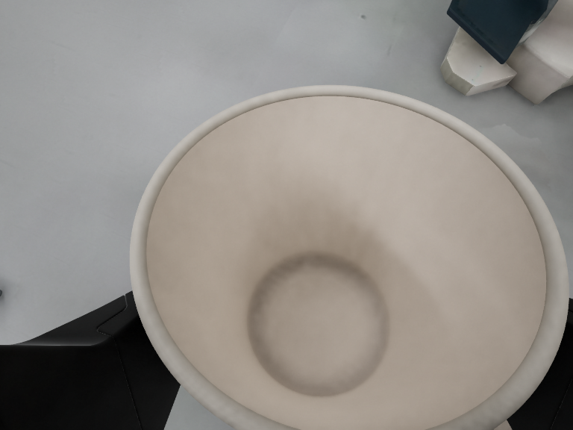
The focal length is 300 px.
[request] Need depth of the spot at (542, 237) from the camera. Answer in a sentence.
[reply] The z-distance from the camera to the spot at (542, 237) is 6.1 centimetres.
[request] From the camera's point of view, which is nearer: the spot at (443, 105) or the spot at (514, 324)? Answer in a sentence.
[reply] Out of the spot at (443, 105) and the spot at (514, 324), closest to the camera is the spot at (514, 324).
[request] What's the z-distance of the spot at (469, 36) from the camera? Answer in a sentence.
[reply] The camera sees the spot at (469, 36) at a depth of 19.7 centimetres.
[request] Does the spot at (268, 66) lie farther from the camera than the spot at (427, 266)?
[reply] Yes
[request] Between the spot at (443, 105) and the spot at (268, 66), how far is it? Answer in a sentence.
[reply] The distance from the spot at (268, 66) to the spot at (443, 105) is 11.8 centimetres.
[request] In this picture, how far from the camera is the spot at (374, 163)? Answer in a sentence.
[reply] Measured from the camera, the spot at (374, 163) is 10.4 centimetres away.
